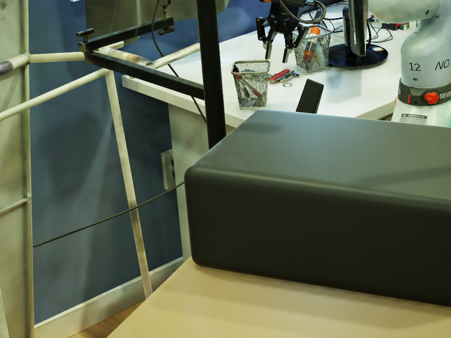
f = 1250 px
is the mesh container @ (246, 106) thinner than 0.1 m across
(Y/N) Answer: Y.
